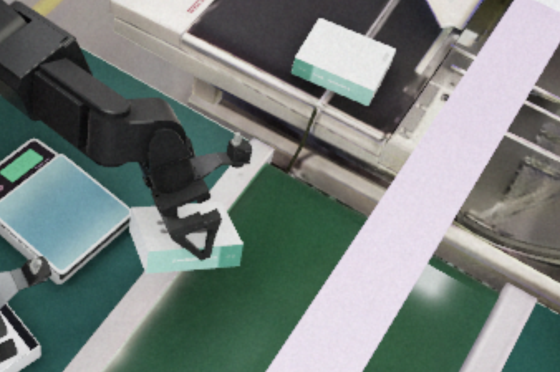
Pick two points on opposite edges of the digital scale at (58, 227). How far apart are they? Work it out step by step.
Physical span ≈ 15.0 cm
Opposite edges: (13, 244), (80, 168)
Apparent span = √((80 - 13)² + (244 - 168)²) = 101 px
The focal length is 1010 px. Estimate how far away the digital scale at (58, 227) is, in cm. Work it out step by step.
Depth = focal length × physical span / apparent span = 1010 × 15.0 / 101 = 150.0 cm
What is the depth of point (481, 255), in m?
1.511
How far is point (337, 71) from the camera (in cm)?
149.1
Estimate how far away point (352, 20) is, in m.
1.622
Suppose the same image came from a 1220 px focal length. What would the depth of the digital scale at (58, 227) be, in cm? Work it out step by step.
Depth = focal length × physical span / apparent span = 1220 × 15.0 / 101 = 181.2 cm
